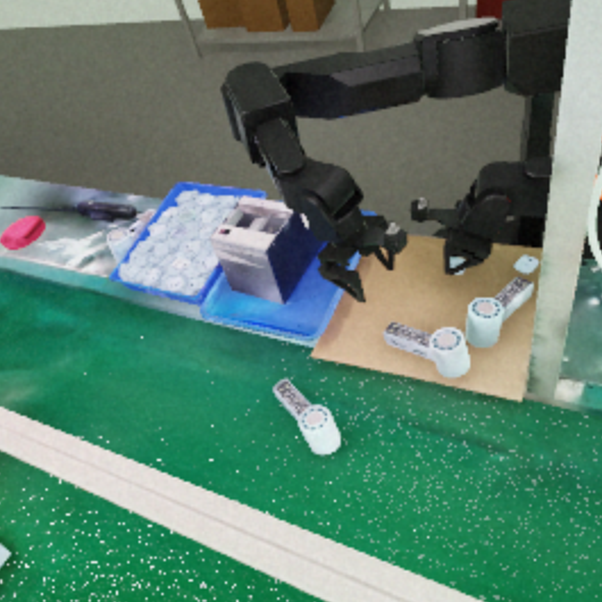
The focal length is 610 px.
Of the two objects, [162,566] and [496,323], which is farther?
[496,323]

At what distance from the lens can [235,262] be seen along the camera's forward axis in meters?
1.129

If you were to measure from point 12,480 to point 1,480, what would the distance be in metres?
0.024

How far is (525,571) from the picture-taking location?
79.5 cm

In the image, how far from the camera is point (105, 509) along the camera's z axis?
0.979m

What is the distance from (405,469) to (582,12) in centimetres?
63.4

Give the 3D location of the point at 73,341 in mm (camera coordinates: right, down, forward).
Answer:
(-477, 86, 1251)

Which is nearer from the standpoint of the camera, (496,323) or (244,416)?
(496,323)

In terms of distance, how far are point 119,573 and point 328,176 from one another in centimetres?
67.2

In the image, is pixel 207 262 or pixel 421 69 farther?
pixel 207 262

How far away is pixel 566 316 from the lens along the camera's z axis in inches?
30.97

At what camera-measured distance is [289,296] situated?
1167 millimetres

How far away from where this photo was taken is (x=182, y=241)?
50.88 inches

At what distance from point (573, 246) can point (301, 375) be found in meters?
0.519

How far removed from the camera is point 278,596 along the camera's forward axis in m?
0.835

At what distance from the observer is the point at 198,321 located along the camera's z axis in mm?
1211

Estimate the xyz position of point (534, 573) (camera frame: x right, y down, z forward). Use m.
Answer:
(0.300, 0.353, 0.791)
